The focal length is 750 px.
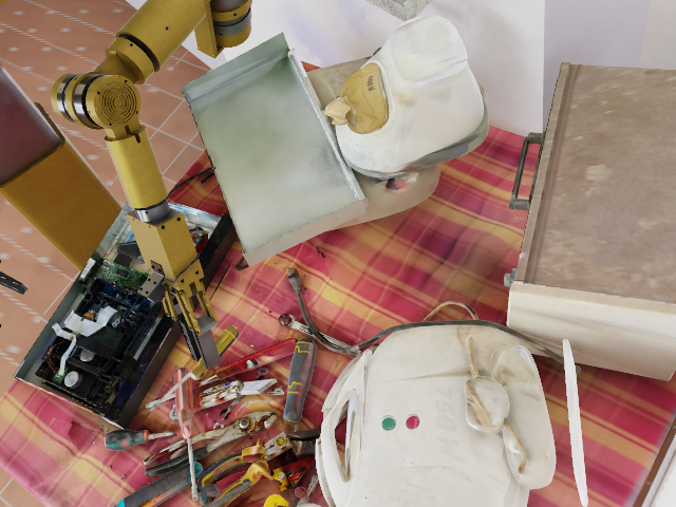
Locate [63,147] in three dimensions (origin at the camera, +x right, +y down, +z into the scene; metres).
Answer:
(-0.521, -0.202, 1.422)

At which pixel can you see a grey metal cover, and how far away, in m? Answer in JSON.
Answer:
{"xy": [267, 112], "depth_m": 1.230}

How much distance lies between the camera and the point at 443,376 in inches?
36.04

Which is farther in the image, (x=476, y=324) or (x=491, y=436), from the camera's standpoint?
(x=476, y=324)

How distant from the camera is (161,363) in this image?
1157 millimetres

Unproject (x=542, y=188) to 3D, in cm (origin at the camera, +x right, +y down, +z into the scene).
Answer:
(25.7, -8.2, 94.1)

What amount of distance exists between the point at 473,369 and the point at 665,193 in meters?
0.313

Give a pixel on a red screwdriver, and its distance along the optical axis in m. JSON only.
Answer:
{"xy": [255, 361], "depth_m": 1.112}

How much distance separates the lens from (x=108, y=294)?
4.013 feet

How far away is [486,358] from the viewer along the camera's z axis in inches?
36.10

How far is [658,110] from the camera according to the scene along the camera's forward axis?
37.97 inches

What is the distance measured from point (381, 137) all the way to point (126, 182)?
356mm

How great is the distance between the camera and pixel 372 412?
93.1 cm

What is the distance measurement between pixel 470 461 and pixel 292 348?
1.158 feet

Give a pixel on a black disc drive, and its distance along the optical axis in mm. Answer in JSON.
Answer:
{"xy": [111, 345], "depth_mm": 1150}

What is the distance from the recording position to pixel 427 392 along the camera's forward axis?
910mm

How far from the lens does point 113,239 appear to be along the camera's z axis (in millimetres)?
1302

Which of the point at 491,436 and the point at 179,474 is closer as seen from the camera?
the point at 491,436

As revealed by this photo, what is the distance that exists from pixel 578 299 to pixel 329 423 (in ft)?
1.132
